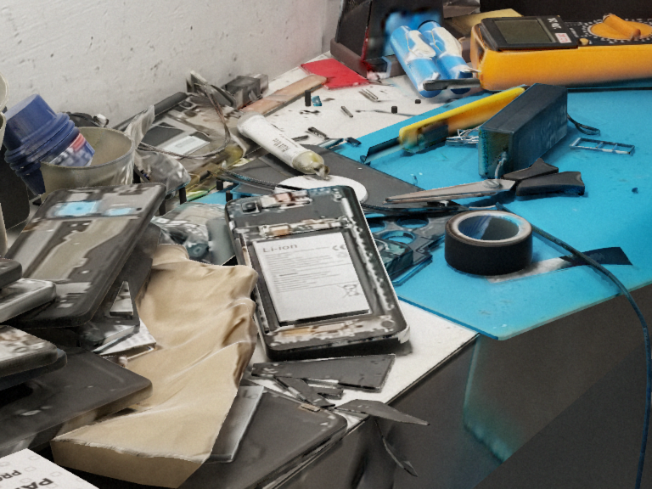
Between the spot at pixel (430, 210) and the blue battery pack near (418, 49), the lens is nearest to the spot at pixel (430, 210).
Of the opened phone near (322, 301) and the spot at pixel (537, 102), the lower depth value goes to the opened phone near (322, 301).
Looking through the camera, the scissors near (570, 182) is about 1.3 m away.
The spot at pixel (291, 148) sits 1.3 m from the camera.
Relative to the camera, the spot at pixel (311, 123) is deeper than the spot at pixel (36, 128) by 0.2 m.
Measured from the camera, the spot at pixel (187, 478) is 1.0 m away.
